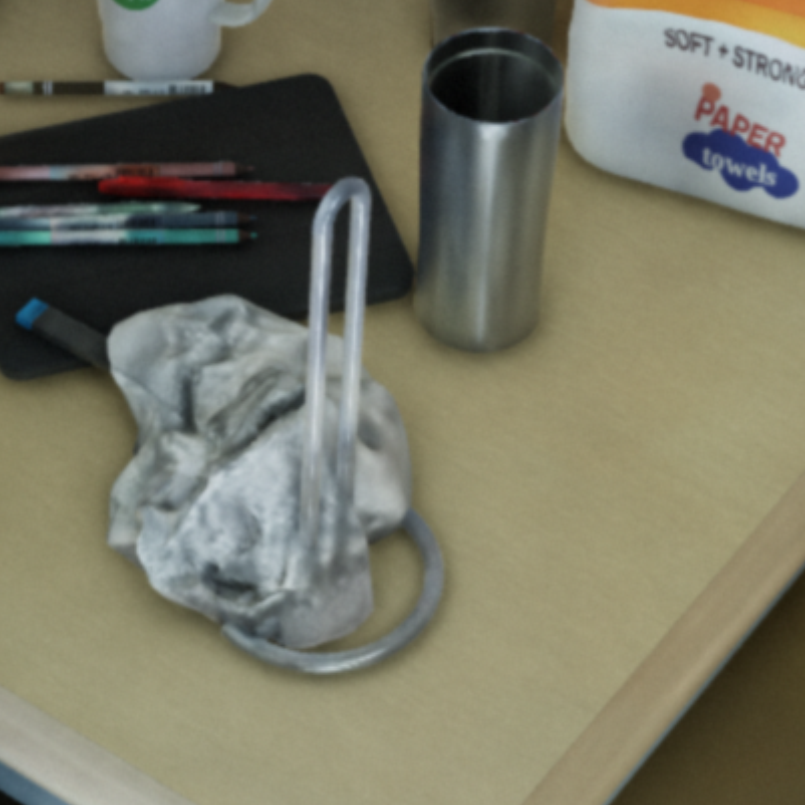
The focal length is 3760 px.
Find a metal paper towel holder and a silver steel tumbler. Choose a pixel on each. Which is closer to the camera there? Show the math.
Metal paper towel holder: at (316, 374), depth ≈ 193.0 cm
Silver steel tumbler: at (518, 81), depth ≈ 212.6 cm
Comparison: 193.0 < 212.6
Closer: metal paper towel holder
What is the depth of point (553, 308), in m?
2.224
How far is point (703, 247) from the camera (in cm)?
225.9
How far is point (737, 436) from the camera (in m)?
2.160
